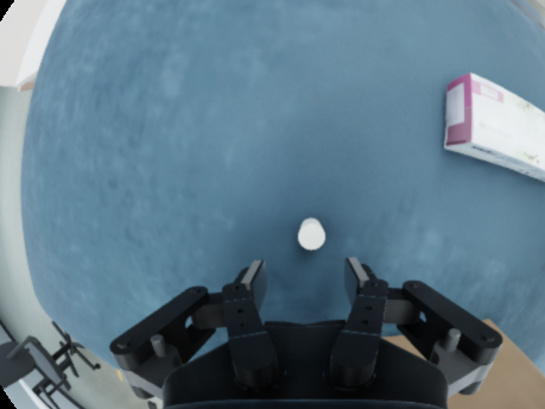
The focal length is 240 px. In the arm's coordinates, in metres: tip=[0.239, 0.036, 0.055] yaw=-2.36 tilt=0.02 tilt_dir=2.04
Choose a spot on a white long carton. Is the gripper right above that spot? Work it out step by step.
White long carton: at (488, 130)
Spot straight below the gripper: (305, 247)
Offset right in the image: about 0.150 m
Offset up in the image: about 0.098 m
Image right, in the arm's axes = (cos(yaw), sin(yaw)) = (cos(-2.36), sin(-2.36)) = (-0.710, -0.704)
Image up, in the arm's axes = (-sin(yaw), cos(yaw)) = (0.704, -0.710)
Move = offset right * image right + offset up * image up = 0.150 * (-0.710, -0.704) + 0.098 * (0.704, -0.710) = (-0.038, -0.175) m
Goal = tip + move = (0.239, 0.036) + (-0.038, -0.175) = (0.201, -0.139) m
Distance to move = sqrt((-0.038)^2 + (-0.175)^2) = 0.179 m
Lined up (within 0.02 m)? 0.179 >= 0.02, so no
